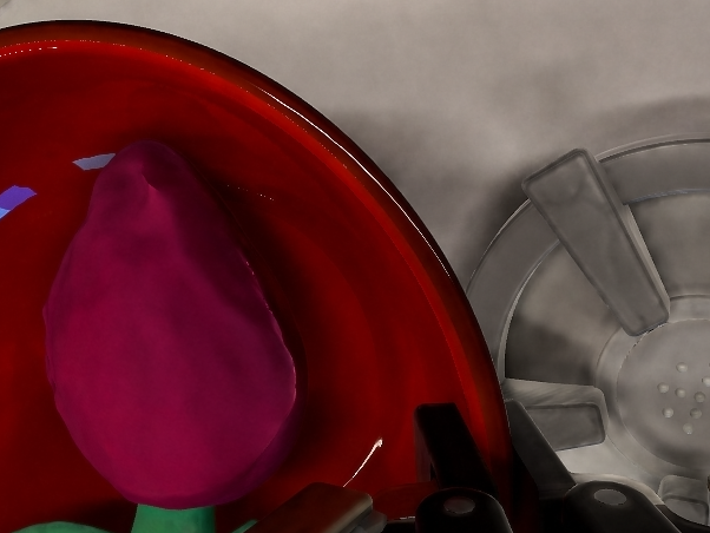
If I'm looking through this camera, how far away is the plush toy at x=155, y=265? The picture puts the plush toy at x=155, y=265 at a depth of 17.6 centimeters.
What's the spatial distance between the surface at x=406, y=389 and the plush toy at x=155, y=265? The estimated distance from the plush toy at x=155, y=265 to the surface at x=406, y=389 is 6.2 centimeters.
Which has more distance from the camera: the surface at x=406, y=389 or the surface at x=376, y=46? Of the two, the surface at x=376, y=46 and the surface at x=406, y=389, the farther is the surface at x=376, y=46.
